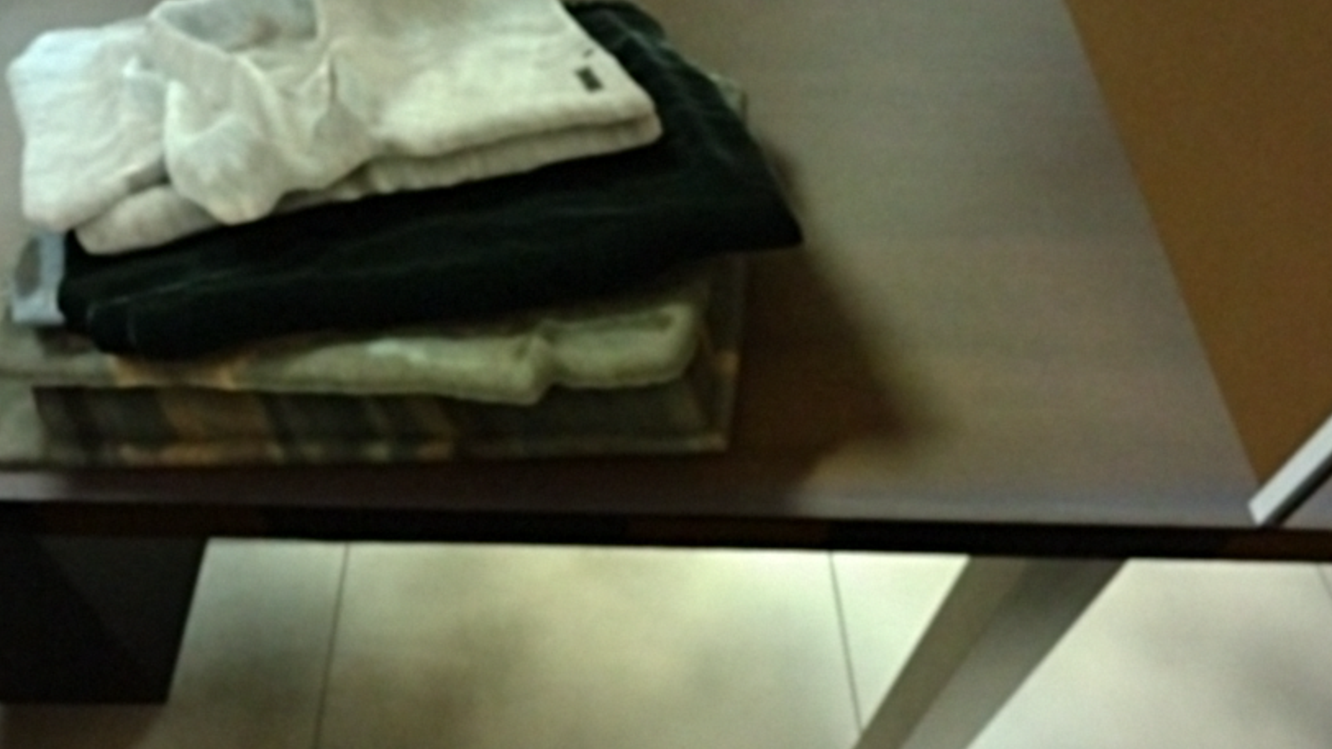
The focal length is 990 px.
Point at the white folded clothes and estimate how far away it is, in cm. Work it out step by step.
Pixel: (404, 63)
Edges: (18, 120), (562, 9)
Apparent size = √((562 - 18)² + (120 - 9)²) = 555 px
Physical size ≈ 22.4 cm
Depth = focal length · physical size / apparent size = 990 · 22.4 / 555 = 40.0 cm
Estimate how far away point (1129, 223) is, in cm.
45.3
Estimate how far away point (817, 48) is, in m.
0.536
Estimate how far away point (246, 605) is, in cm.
119.0
